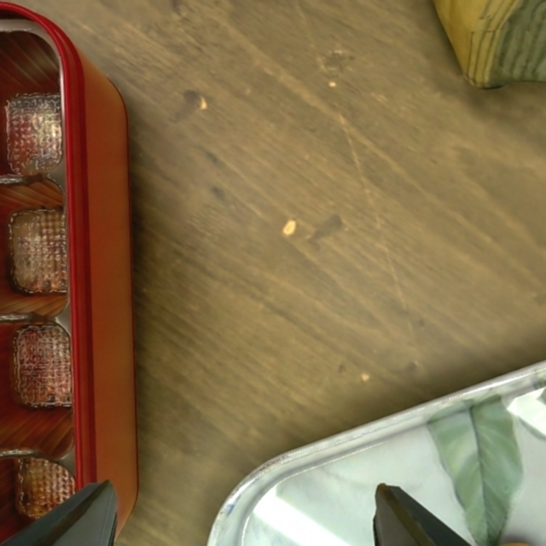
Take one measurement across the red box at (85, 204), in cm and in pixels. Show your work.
Actual span ≈ 16.7 cm
Endpoints: (57, 25), (134, 505)
Apparent span = √((134 - 57)² + (505 - 25)²) = 486 px
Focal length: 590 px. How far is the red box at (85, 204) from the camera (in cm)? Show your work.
Depth = focal length · actual span / apparent span = 590 · 16.7 / 486 = 20.3 cm
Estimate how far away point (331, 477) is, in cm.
22.7
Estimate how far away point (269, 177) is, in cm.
23.0
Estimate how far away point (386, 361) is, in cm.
23.2
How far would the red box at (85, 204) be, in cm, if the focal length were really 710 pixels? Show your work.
Depth = focal length · actual span / apparent span = 710 · 16.7 / 486 = 24.4 cm
